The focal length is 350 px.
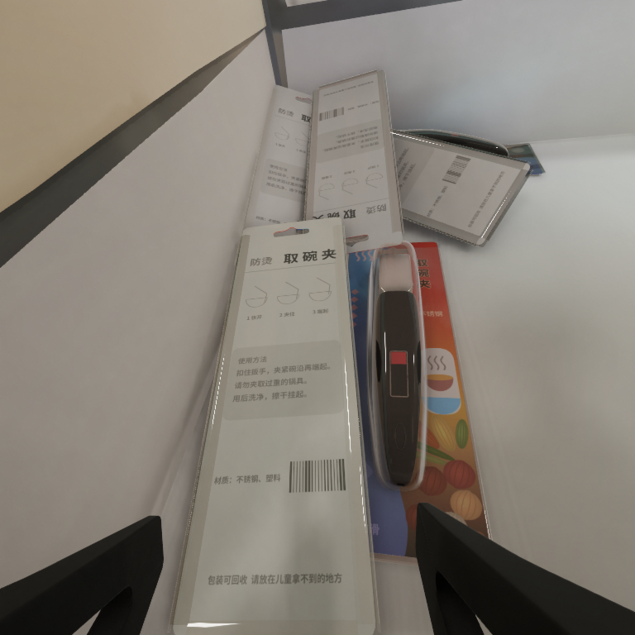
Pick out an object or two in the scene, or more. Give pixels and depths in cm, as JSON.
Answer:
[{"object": "package", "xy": [467, 199], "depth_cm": 27.8}]

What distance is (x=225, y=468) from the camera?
0.500 ft

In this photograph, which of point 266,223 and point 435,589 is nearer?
point 435,589

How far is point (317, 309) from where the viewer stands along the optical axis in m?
0.198

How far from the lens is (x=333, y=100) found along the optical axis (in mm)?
338

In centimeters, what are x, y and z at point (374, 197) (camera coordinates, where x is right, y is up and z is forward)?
(4.3, 8.9, 26.2)

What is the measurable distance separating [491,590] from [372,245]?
0.209m

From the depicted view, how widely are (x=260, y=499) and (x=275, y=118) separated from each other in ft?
1.041

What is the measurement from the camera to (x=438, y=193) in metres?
0.290

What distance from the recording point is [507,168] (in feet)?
0.883

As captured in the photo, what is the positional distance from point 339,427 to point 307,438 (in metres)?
0.015

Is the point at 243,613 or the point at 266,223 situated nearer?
the point at 243,613

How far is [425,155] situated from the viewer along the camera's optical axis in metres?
0.303

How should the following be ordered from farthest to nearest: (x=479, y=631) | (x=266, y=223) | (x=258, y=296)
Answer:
(x=266, y=223) > (x=258, y=296) > (x=479, y=631)

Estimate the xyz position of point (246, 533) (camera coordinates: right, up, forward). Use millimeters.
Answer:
(-27, -84, 136)

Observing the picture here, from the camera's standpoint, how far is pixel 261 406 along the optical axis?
167mm

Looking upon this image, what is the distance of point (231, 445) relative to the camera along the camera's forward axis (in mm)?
158

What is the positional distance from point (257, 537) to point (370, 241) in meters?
0.184
